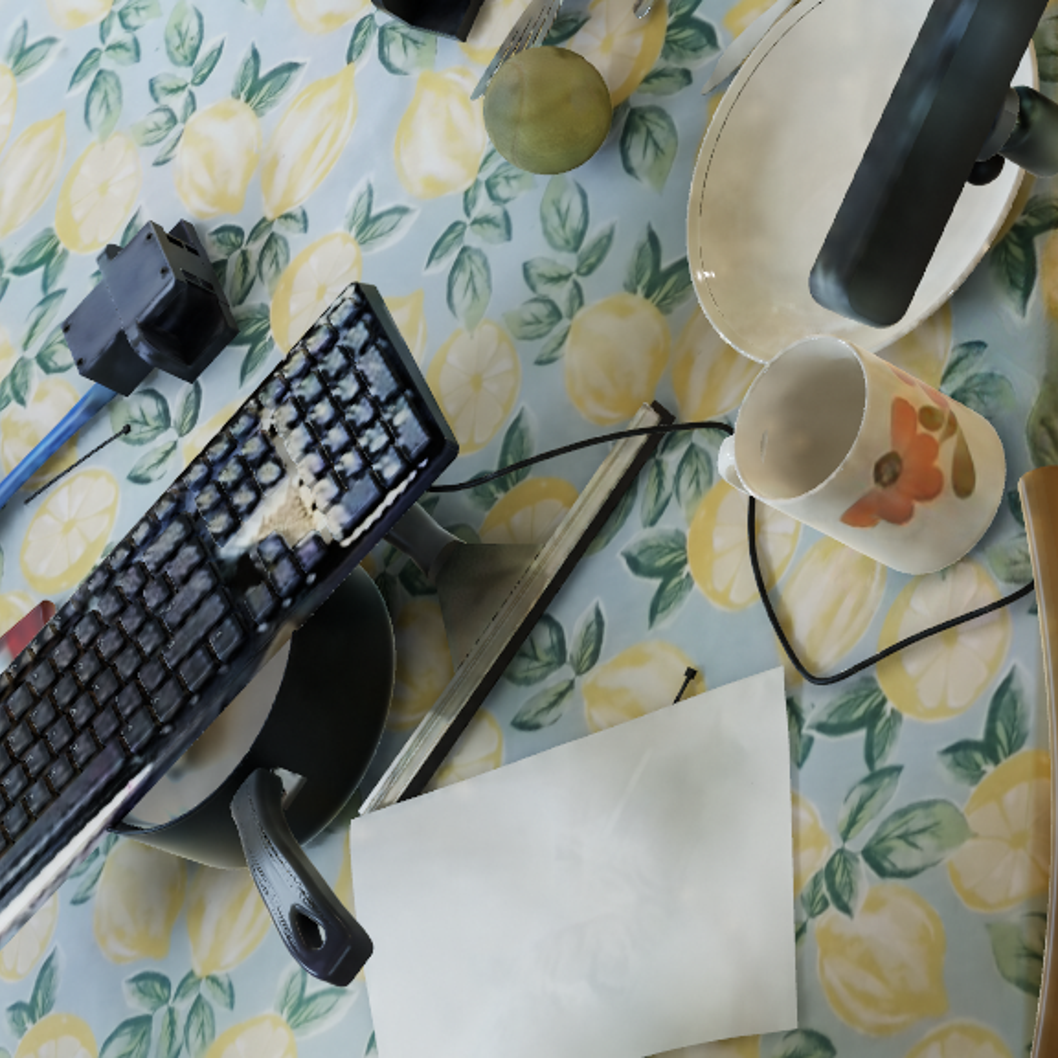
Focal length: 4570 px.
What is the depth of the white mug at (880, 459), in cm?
208.8
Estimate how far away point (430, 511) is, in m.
2.40
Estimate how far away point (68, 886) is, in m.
2.51
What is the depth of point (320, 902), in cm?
217.8
